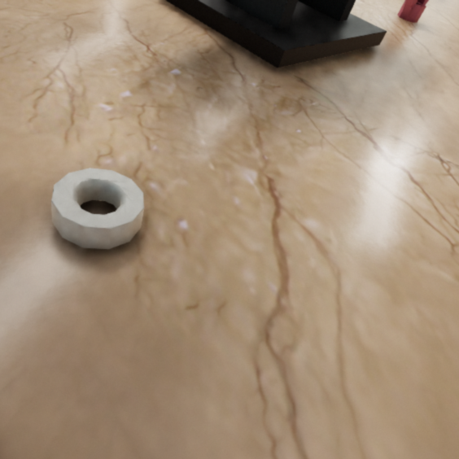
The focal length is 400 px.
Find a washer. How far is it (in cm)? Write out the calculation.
Position in the image: (115, 225)
Endpoints: (51, 205), (143, 211)
Apparent span = √((143 − 51)² + (211 − 205)²) = 92 px
True span ≈ 3.0 cm
Distance from the camera = focal length × true span ÷ apparent span = 400 × 3.0 ÷ 92 = 13.0 cm
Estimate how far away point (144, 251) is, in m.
0.135
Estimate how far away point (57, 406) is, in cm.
9.6
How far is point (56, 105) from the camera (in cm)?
18.5
